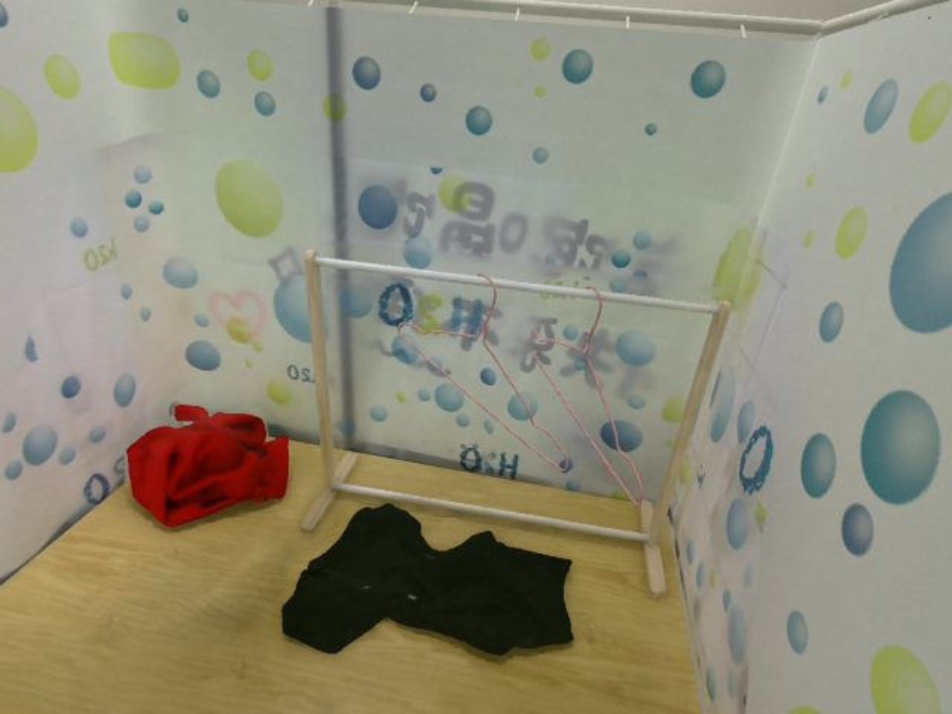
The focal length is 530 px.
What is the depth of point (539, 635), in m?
0.736
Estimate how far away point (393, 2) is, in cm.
81.2
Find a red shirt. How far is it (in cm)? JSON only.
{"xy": [213, 473], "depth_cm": 90.1}
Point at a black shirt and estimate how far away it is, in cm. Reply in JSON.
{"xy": [345, 601], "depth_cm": 75.8}
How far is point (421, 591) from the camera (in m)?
0.782
